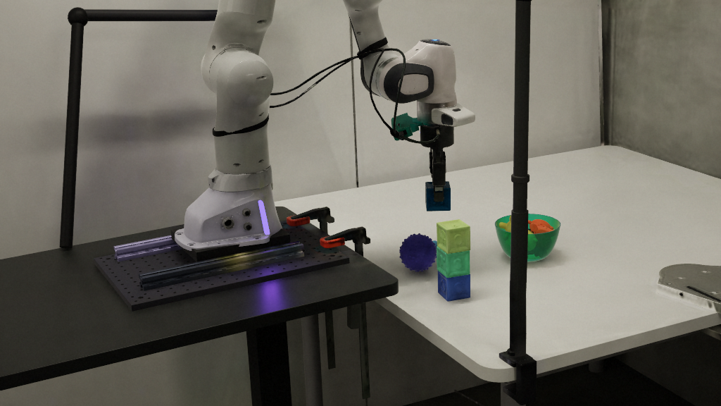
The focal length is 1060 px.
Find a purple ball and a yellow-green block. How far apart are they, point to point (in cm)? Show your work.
Purple ball: at (414, 250), depth ≈ 235.8 cm
Yellow-green block: at (458, 241), depth ≈ 219.7 cm
Offset in the image plane ≈ 8.8 cm
Depth offset = 235.8 - 219.7 = 16.1 cm
Straight-line distance = √(offset in the image plane² + depth offset²) = √(8.8² + 16.1²) = 18.3 cm
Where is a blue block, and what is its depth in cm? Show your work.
Location: (454, 287)
Edges: (437, 286), (470, 286)
Size in pixels = 470 - 437 = 33 px
Real size ≈ 7.2 cm
Distance from the camera = focal length · real size / size in pixels = 1060 · 7.2 / 33 = 231.3 cm
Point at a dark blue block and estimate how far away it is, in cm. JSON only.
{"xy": [438, 207], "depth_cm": 237.2}
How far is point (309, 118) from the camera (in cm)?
295.6
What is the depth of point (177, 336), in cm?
187.9
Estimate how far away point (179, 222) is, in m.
2.87
